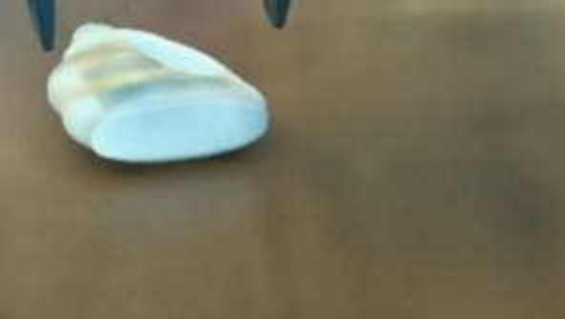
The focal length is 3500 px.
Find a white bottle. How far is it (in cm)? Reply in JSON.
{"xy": [94, 92], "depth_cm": 113.8}
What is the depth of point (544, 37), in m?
1.276
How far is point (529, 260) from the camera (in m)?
1.083
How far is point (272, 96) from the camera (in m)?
1.208
